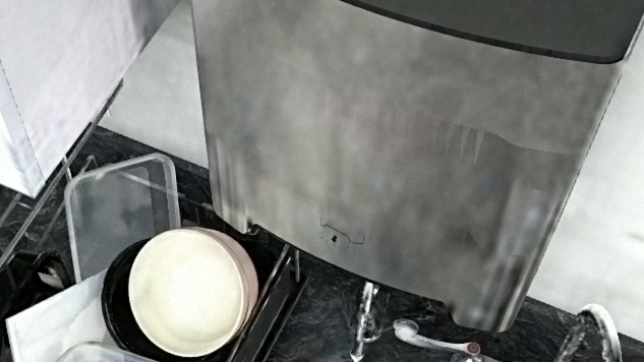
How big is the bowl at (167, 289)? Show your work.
Physical span ≈ 15.0 cm
Edges: (187, 229), (187, 356)
Span in pixels = 356 - 229 = 127 px
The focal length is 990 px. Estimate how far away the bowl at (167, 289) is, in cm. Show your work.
Depth = focal length × physical span / span in pixels = 990 × 15.0 / 127 = 116.9 cm
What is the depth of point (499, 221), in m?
0.799
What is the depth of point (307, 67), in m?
0.740
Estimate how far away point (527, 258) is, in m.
0.836
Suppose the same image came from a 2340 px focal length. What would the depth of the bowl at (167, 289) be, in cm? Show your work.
Depth = focal length × physical span / span in pixels = 2340 × 15.0 / 127 = 276.4 cm
